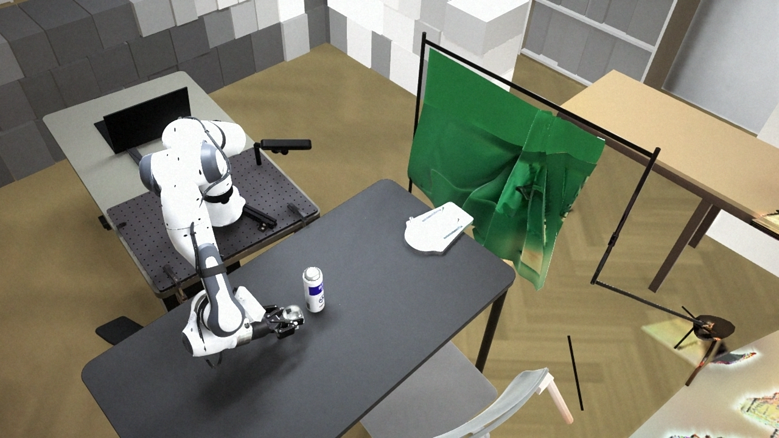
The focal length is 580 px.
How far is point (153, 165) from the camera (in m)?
1.510
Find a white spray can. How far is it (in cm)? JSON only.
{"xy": [315, 275], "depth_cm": 178.7}
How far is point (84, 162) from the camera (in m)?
2.343
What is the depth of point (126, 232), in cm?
208.1
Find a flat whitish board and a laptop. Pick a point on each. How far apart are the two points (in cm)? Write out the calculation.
Flat whitish board: pixel (428, 229), depth ≈ 214.7 cm
Laptop: pixel (123, 126), depth ≈ 229.1 cm
Difference in the image plane ≈ 126.1 cm
Depth difference = 229.1 - 214.7 = 14.4 cm
Straight-line distance = sqrt(difference in the image plane^2 + depth difference^2) = sqrt(126.1^2 + 14.4^2) = 126.9 cm
